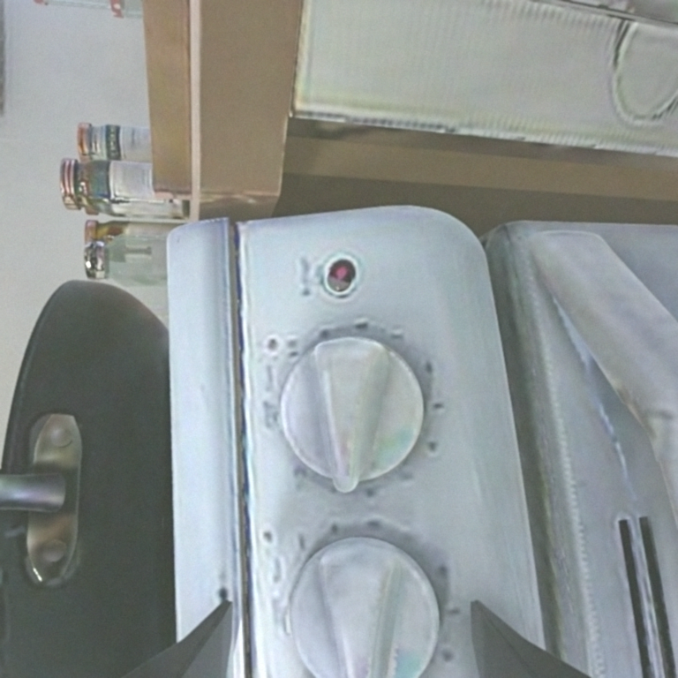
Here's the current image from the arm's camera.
**Question:** After a 57cm push forward along its pointing axis, is the end effector still shy of the spice jar at x=115, y=192? True or false?
**Answer:** false

**Question:** Using the camera on the wrist, should the hand be nudged up or down to point right at the spice jar at x=115, y=192?
**Answer:** up

**Question:** Estimate how far the spice jar at x=115, y=192 sits to the left or right of the gripper tips.
**Answer:** left by 20.7cm

